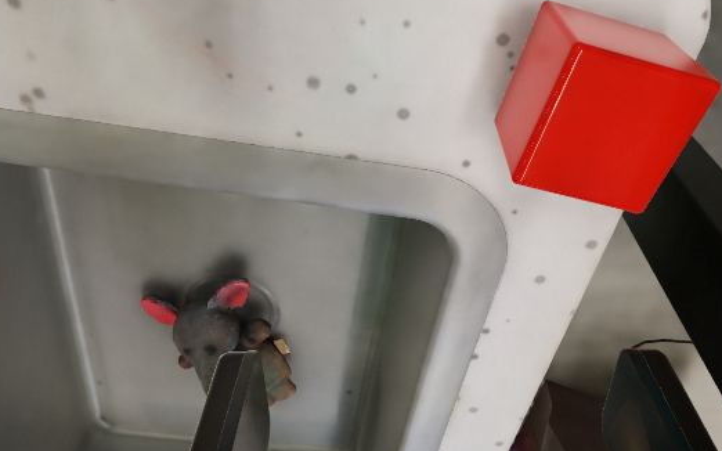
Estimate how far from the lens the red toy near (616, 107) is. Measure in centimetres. About 11 centimetres.
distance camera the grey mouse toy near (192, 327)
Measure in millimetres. About 257 millimetres.
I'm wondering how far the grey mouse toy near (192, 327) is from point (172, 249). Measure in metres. About 0.03 metres.
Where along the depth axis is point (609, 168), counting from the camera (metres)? About 0.12 metres.
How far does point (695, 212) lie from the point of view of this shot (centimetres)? About 44 centimetres.
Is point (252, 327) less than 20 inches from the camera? Yes.
